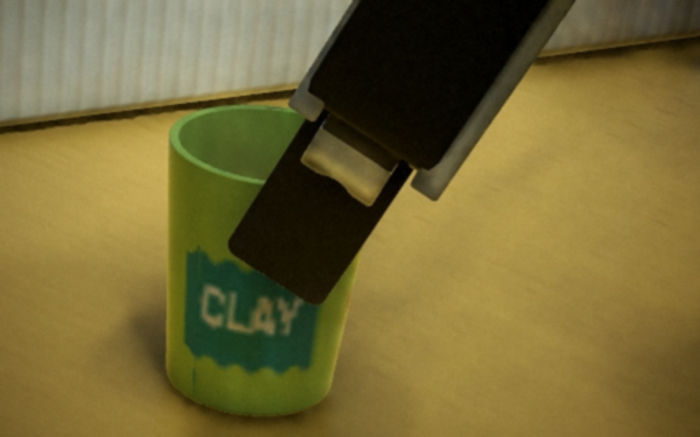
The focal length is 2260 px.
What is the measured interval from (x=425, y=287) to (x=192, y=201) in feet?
0.344

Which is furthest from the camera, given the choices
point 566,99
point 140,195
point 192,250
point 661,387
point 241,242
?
point 566,99

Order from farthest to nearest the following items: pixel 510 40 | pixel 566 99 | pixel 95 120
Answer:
pixel 566 99, pixel 95 120, pixel 510 40

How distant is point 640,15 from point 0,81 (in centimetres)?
23.1

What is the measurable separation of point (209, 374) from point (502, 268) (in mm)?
116

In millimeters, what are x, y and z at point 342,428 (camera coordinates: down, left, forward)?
(45, 2, 481)

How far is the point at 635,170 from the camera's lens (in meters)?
0.641

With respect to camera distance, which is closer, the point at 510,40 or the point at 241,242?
the point at 510,40

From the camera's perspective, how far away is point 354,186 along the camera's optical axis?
41.1cm

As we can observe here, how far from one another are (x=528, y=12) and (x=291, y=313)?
0.374ft

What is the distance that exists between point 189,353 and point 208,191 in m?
0.039

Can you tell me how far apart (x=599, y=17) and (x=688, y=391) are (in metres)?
0.228

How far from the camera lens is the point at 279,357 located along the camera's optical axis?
472 millimetres

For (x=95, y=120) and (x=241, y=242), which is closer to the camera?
(x=241, y=242)

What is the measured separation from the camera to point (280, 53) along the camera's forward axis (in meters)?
0.650

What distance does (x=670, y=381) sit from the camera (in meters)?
0.520

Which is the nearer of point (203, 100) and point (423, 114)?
point (423, 114)

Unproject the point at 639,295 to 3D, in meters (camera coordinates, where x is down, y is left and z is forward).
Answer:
(0.019, -0.072, 0.562)

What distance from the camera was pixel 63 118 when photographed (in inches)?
24.35

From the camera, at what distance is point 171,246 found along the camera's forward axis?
0.474 metres

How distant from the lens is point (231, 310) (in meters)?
0.467

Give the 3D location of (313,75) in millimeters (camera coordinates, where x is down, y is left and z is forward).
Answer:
(-25, 6, 389)

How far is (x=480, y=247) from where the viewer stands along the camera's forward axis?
577 mm
